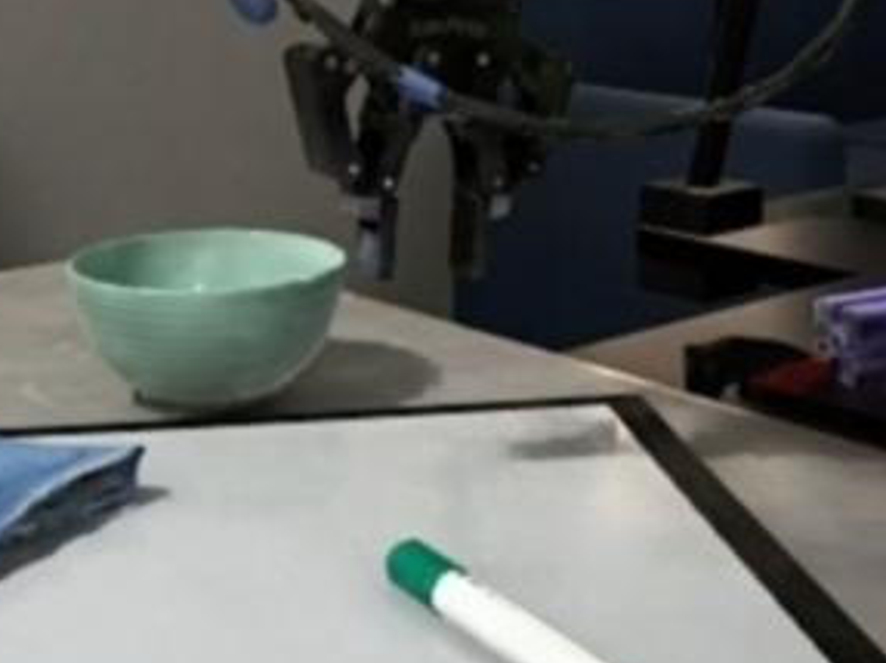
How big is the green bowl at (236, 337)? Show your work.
Actual size ≈ 13.2 cm
Edges: (81, 319), (333, 319)
Size in pixels = 333 - 81 = 252 px
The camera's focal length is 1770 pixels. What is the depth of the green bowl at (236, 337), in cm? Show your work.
Depth = focal length × actual size / size in pixels = 1770 × 13.2 / 252 = 92.7 cm
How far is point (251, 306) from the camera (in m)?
0.893
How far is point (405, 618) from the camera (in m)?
0.649
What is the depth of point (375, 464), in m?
0.817
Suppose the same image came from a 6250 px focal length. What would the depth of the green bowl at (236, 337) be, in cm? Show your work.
Depth = focal length × actual size / size in pixels = 6250 × 13.2 / 252 = 327.4 cm
